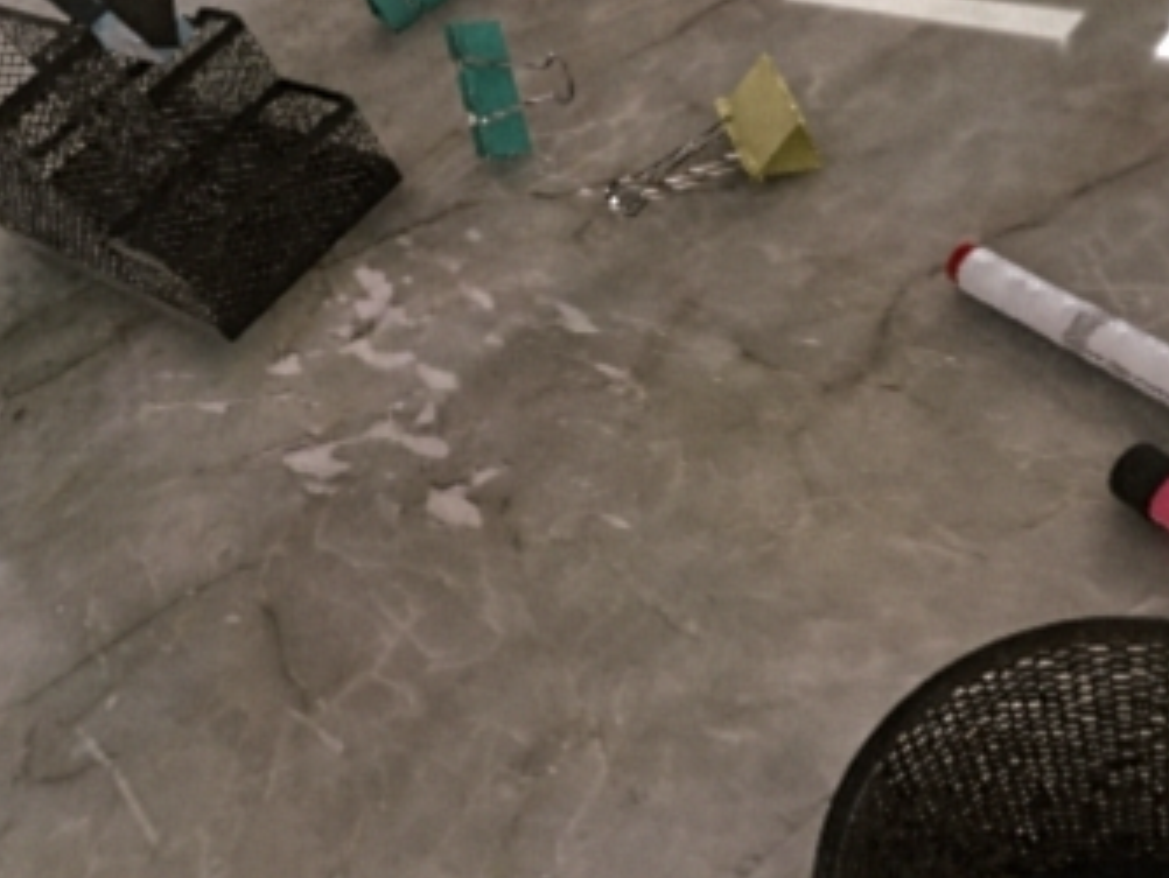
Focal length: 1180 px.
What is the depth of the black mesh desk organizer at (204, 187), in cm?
44.4
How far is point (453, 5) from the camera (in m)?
0.581
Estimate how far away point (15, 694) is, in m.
0.397
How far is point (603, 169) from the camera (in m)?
0.468
